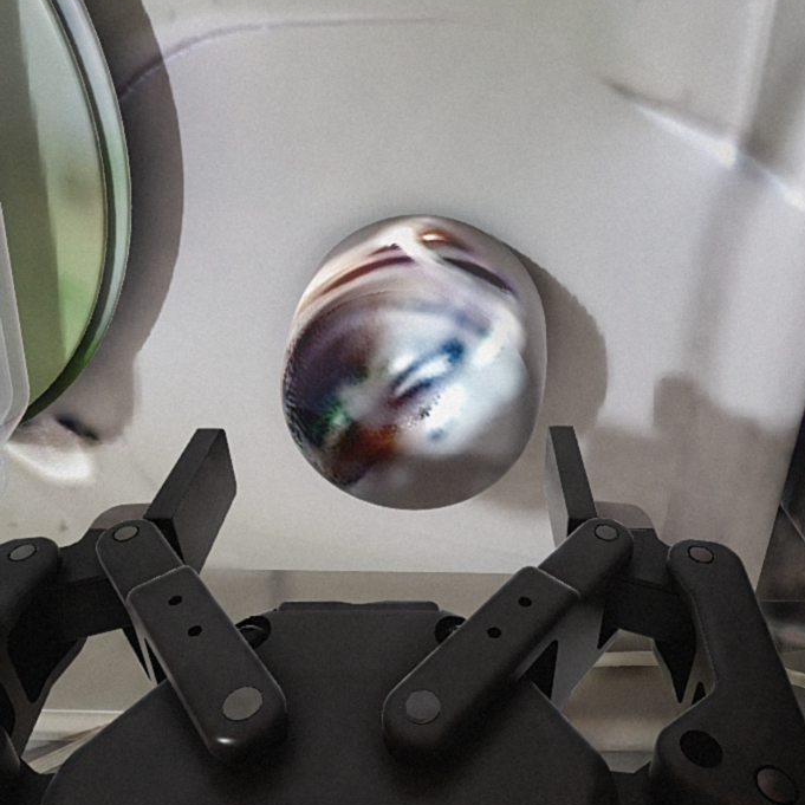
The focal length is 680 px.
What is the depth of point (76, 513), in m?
0.307
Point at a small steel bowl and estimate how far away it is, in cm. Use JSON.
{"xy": [410, 339], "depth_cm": 19.3}
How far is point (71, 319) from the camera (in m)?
0.235
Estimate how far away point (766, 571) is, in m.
0.307
